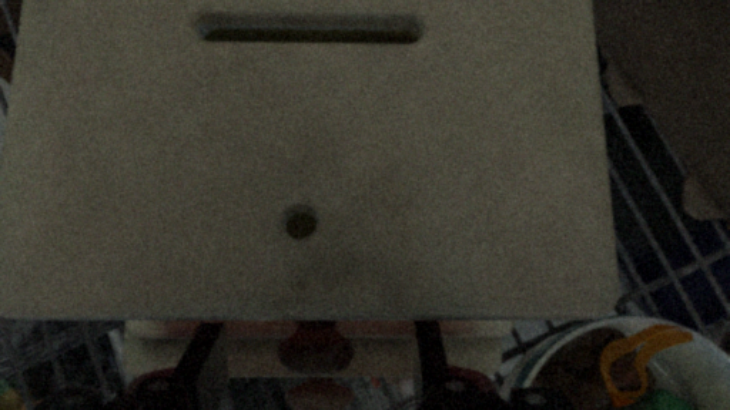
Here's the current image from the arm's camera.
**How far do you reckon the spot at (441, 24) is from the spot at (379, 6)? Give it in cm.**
1.7 centimeters

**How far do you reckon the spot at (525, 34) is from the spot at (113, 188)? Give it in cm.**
11.2 centimeters

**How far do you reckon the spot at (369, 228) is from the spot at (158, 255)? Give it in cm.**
5.0 centimeters

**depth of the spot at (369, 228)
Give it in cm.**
15.8 centimeters

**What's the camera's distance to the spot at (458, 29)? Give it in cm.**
17.1 centimeters

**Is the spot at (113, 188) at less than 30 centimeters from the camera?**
yes

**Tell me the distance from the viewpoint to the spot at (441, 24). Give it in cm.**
17.2 centimeters

